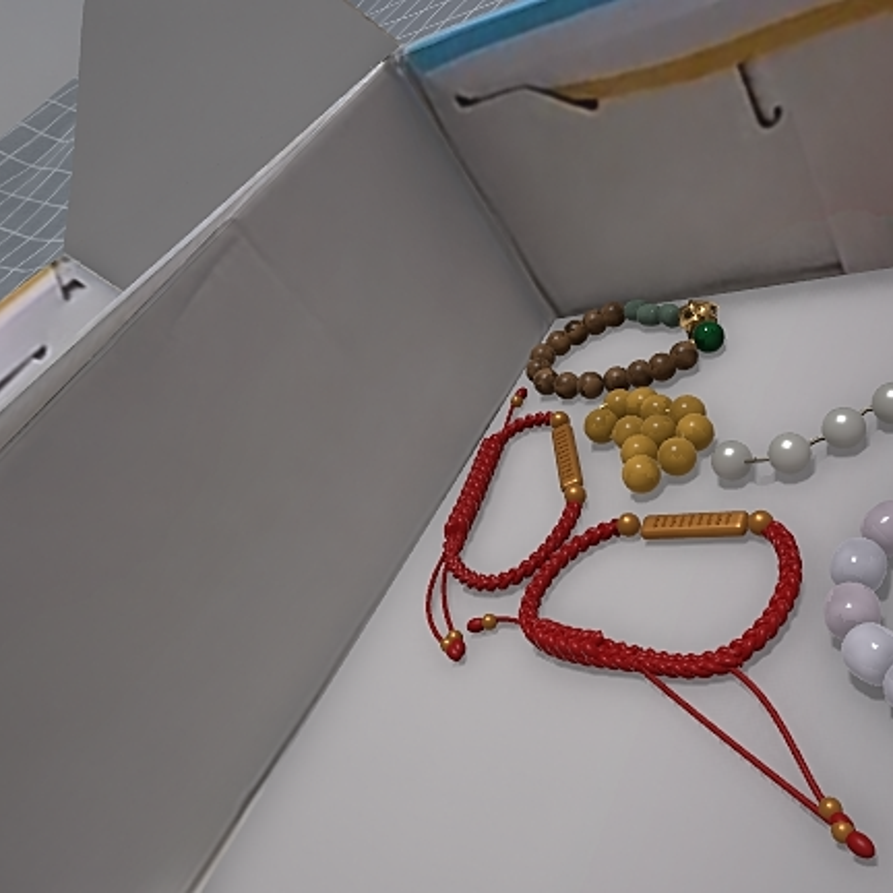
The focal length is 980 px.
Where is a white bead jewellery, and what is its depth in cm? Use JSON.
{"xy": [840, 422], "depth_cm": 25.5}
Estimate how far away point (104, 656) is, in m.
0.239
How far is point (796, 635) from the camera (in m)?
0.224
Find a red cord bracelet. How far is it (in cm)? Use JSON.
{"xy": [635, 660], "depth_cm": 23.3}
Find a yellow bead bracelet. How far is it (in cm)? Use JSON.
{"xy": [639, 422], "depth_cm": 29.7}
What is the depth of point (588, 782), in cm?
22.0
